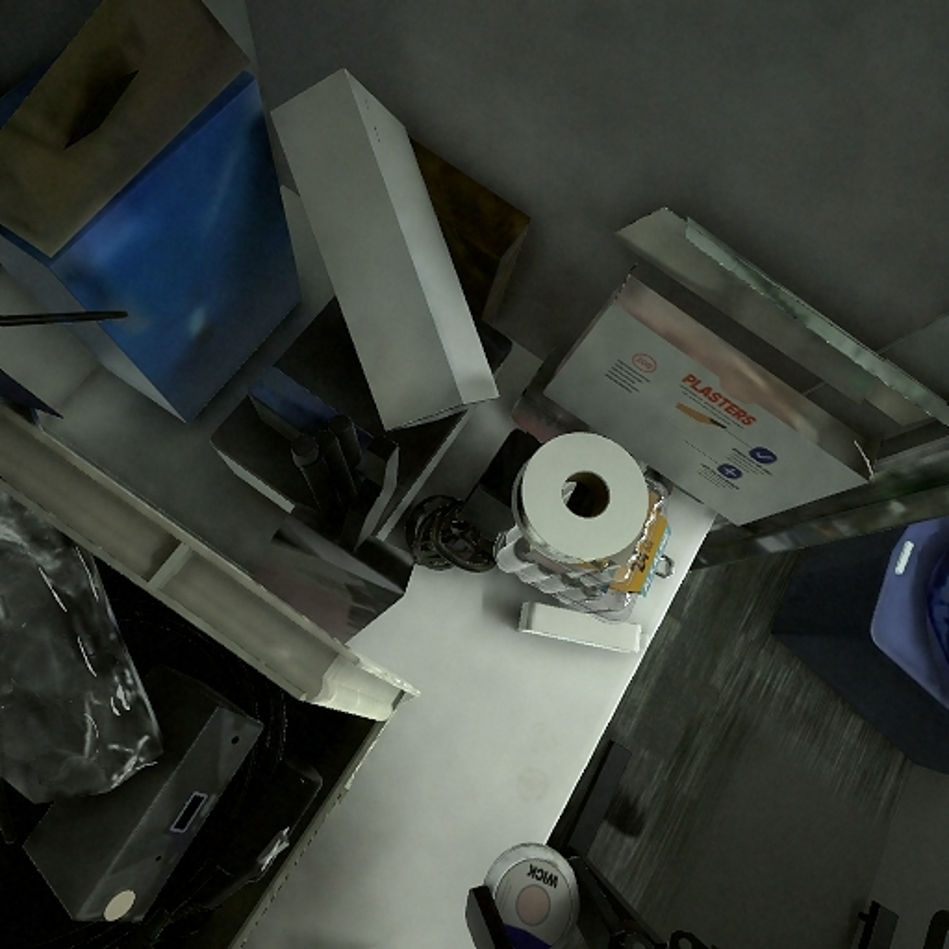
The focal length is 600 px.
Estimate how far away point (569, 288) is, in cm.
34.1
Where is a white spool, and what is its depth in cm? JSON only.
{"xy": [608, 531], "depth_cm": 27.1}
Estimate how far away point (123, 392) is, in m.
0.37
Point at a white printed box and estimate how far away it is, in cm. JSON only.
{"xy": [647, 377], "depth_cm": 29.9}
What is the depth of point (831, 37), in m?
0.18
